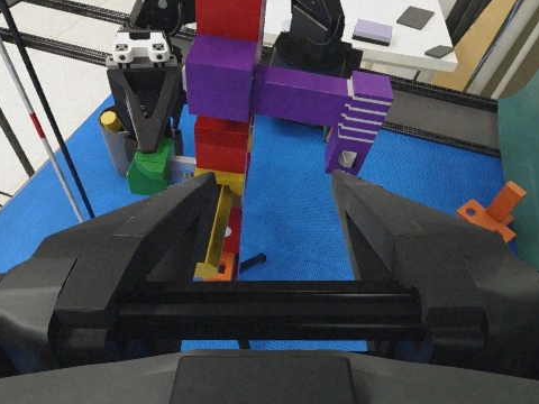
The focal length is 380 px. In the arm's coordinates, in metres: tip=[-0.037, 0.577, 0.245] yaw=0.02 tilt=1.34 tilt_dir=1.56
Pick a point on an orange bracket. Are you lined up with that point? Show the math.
Orange bracket: pixel (496, 211)
Where the gripper would land, going straight down: (240, 373)
Error right in the image ≈ 0.287 m
Error up in the image ≈ 0.157 m
Image right, in the arm's axes = (cos(yaw), sin(yaw)) = (cos(0.02), sin(0.02)) = (1.000, 0.020)
Image up, in the arm's axes = (-sin(yaw), cos(yaw)) = (-0.020, 1.000)
Move = error right × image right + error up × image up = 0.287 × (1.000, 0.020) + 0.157 × (-0.020, 1.000) = (0.284, 0.163) m
Goal = tip + move = (-0.037, 0.577) + (0.284, 0.163) = (0.247, 0.740) m
Distance to move = √(0.284² + 0.163²) = 0.327 m
Lined up (within 0.02 m)? 0.327 ≥ 0.02, so no
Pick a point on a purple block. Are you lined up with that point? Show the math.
Purple block: pixel (274, 97)
Where the gripper would land, going straight down: (240, 373)
Error right in the image ≈ -0.001 m
Error up in the image ≈ 0.039 m
Image right, in the arm's axes = (cos(yaw), sin(yaw)) = (cos(0.02), sin(0.02)) = (1.000, 0.020)
Image up, in the arm's axes = (-sin(yaw), cos(yaw)) = (-0.020, 1.000)
Move = error right × image right + error up × image up = -0.001 × (1.000, 0.020) + 0.039 × (-0.020, 1.000) = (-0.002, 0.039) m
Goal = tip + move = (-0.037, 0.577) + (-0.002, 0.039) = (-0.039, 0.616) m
Distance to move = √((-0.002)² + 0.039²) = 0.039 m
Lined up (within 0.02 m)? 0.039 ≥ 0.02, so no
